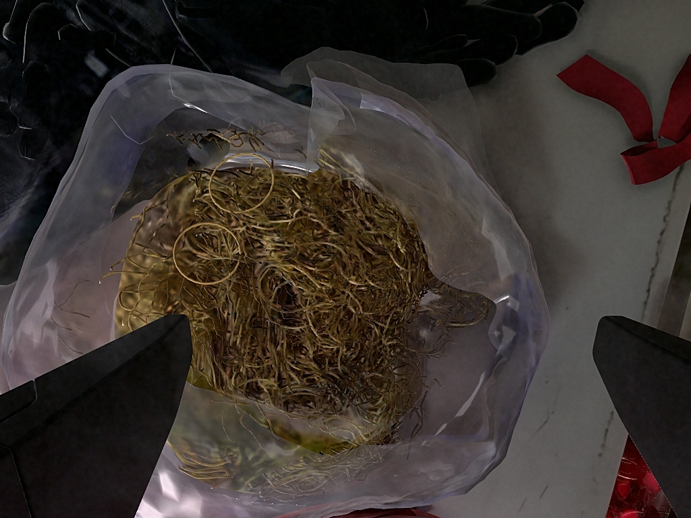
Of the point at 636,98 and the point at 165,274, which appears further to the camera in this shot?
the point at 636,98

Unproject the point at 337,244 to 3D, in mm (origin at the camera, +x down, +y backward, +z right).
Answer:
(-7, -236, -4)

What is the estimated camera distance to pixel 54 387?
7.2cm

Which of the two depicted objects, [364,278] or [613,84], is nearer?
[364,278]

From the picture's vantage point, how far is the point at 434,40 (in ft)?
1.000

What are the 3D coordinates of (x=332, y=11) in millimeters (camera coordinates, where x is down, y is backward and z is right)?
(-125, -257, -7)

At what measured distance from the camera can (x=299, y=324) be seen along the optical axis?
0.239 m

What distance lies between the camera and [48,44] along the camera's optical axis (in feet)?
0.827

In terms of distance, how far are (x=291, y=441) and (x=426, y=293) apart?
0.104 m

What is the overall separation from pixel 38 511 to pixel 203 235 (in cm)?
18.1

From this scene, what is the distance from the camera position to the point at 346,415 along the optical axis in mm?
249

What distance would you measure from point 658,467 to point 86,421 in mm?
94

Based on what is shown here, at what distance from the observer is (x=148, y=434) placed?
0.089 metres

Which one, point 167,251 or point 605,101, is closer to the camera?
point 167,251

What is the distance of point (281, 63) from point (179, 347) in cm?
19.0

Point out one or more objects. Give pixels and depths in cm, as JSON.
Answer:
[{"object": "red bow", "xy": [656, 167], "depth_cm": 28.9}]

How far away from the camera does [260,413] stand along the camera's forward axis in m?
0.237

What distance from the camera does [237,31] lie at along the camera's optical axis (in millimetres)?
242
